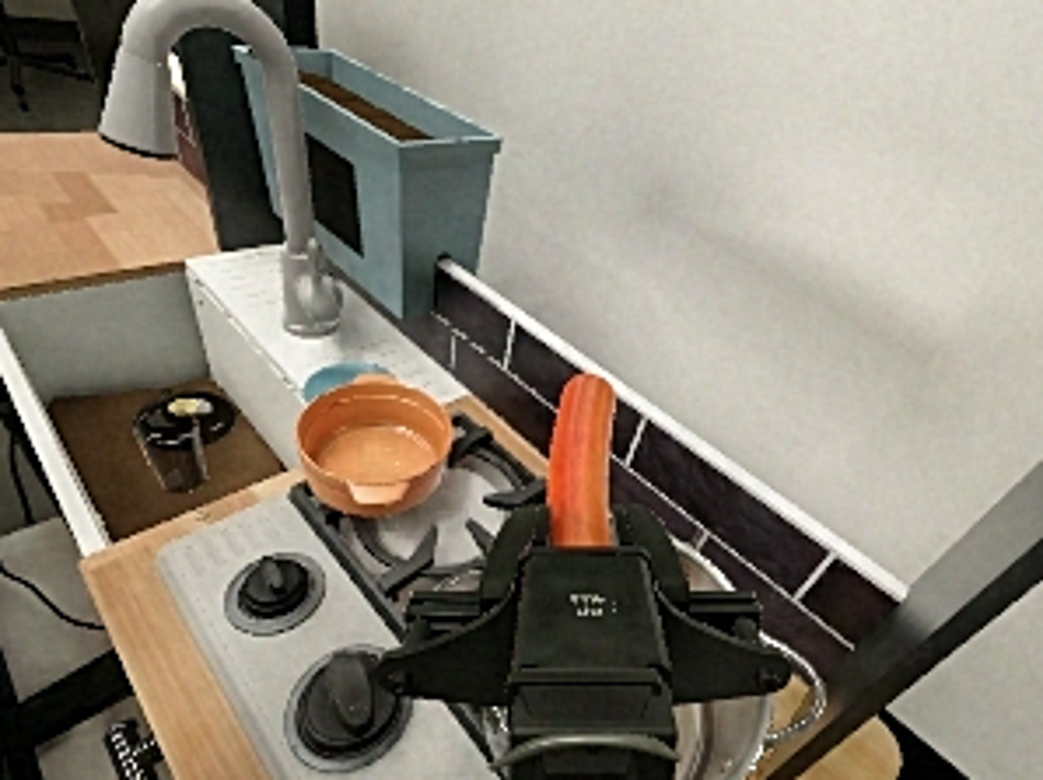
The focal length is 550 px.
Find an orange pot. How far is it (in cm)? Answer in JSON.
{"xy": [351, 463], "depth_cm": 35.2}
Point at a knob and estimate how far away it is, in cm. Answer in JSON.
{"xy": [344, 704], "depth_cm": 24.6}
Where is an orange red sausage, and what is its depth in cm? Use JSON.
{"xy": [568, 477], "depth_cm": 20.9}
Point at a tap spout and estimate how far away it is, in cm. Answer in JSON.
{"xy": [155, 12], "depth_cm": 31.4}
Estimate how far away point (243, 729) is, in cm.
26.1
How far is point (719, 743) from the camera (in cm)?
25.2
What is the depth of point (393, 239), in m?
0.42
